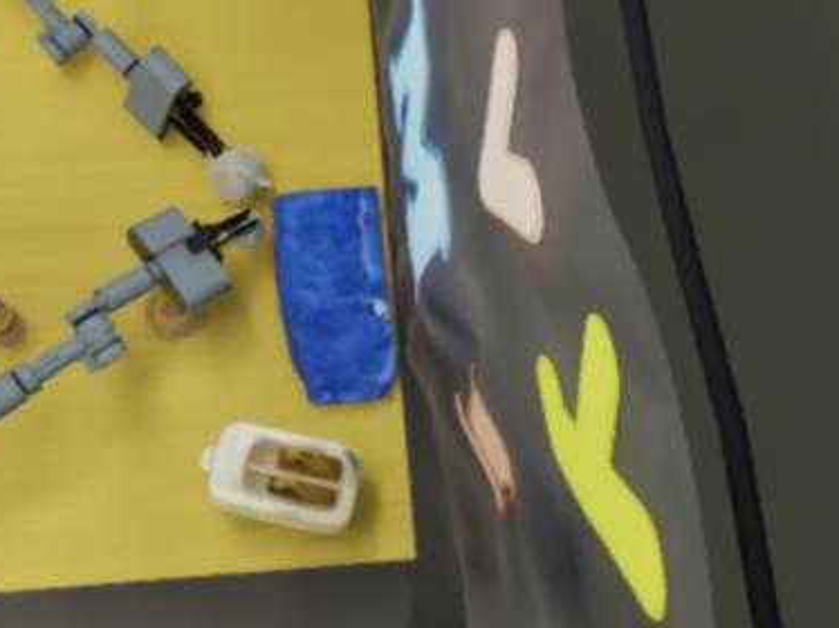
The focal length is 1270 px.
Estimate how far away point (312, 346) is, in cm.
209.5
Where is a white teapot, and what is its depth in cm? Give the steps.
Pixel: (247, 167)
Opposite edges: (210, 182), (262, 157)
Size in the image = sqrt((262 - 210)**2 + (182 - 157)**2) = 58 px
True size ~ 9.4 cm
Distance = focal length * true size / size in the image = 1270 * 9.4 / 58 = 205.8 cm
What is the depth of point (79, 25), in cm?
214.0
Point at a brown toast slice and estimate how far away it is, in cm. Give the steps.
Pixel: (317, 499)
Opposite edges: (269, 484), (336, 499)
Size in the image = sqrt((336 - 269)**2 + (499 - 484)**2) = 69 px
True size ~ 10.6 cm
Distance = focal length * true size / size in the image = 1270 * 10.6 / 69 = 195.1 cm
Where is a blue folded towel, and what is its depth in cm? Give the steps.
Pixel: (310, 247)
Opposite edges: (322, 190), (345, 403)
Size in the image = sqrt((345 - 322)**2 + (403 - 190)**2) = 214 px
True size ~ 36.6 cm
Distance = focal length * true size / size in the image = 1270 * 36.6 / 214 = 217.2 cm
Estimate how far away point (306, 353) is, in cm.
208.9
